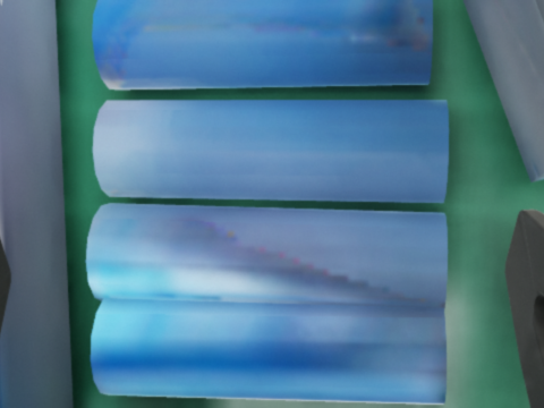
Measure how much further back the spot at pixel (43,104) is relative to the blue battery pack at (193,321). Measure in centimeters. The spot at pixel (43,104) sits 2.5 cm further back.
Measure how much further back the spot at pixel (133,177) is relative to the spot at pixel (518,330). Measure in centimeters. The spot at pixel (133,177) sits 5.5 cm further back.
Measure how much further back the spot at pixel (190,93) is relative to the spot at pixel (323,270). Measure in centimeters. The spot at pixel (190,93) sits 3.6 cm further back.
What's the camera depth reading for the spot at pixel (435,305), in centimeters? It's roughly 16.1 cm from the lens.
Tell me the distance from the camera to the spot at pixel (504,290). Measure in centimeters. Around 17.9 cm.
